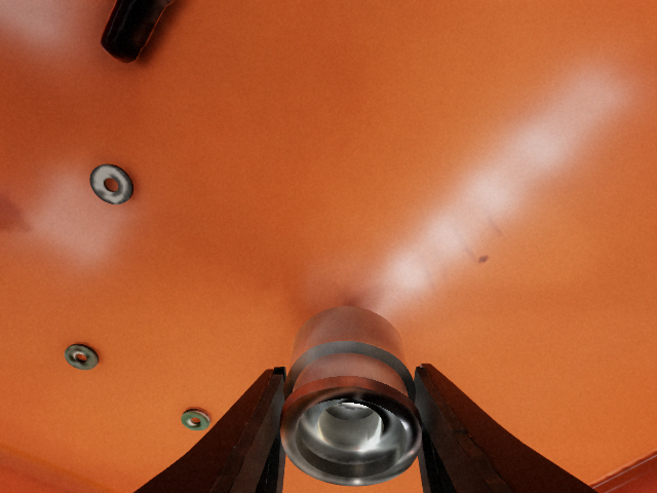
In camera coordinates, the green washer @ x=190, y=423 has a depth of 5.5 inches.
Seen from the camera, the grey metal washer @ x=106, y=173 lies at a depth of 3.8 inches.
Of the silver reel spool @ x=343, y=364 and the dark washer @ x=91, y=354, the one farther from the camera is the dark washer.
Between the point at x=477, y=349 and the point at x=485, y=459, the one closer to the camera is the point at x=485, y=459.
Along the camera's viewing axis, the point at x=486, y=153 is 3.8 inches out.
Comparing the point at x=559, y=147 with the point at x=515, y=420, the object at greater depth is the point at x=515, y=420.
